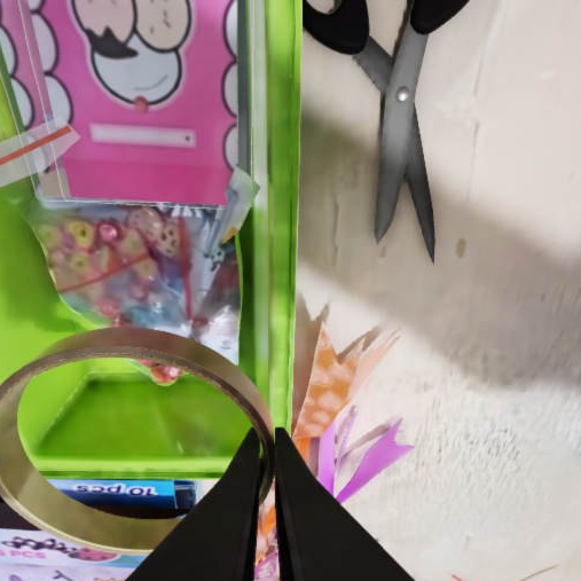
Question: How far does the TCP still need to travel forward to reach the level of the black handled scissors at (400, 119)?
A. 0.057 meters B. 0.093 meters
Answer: B. 0.093 meters

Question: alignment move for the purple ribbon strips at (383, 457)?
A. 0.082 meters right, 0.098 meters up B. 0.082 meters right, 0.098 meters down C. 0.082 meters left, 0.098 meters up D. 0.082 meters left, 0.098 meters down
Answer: B. 0.082 meters right, 0.098 meters down

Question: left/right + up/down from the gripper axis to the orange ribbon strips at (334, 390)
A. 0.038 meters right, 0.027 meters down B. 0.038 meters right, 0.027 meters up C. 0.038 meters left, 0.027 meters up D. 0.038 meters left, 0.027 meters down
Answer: A. 0.038 meters right, 0.027 meters down

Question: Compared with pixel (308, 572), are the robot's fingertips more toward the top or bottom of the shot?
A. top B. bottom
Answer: A. top

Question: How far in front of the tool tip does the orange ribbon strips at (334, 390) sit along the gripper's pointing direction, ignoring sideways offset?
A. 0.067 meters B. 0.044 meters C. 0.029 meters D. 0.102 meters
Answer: A. 0.067 meters

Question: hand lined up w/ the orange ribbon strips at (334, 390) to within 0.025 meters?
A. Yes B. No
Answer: B. No

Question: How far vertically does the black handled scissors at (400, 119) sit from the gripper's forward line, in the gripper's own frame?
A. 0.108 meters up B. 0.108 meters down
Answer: A. 0.108 meters up

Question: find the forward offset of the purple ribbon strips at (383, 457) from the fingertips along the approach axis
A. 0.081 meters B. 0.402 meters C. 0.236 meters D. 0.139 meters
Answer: A. 0.081 meters

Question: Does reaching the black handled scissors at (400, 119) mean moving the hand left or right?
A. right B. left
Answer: A. right

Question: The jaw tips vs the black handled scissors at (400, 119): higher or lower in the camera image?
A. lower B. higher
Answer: A. lower

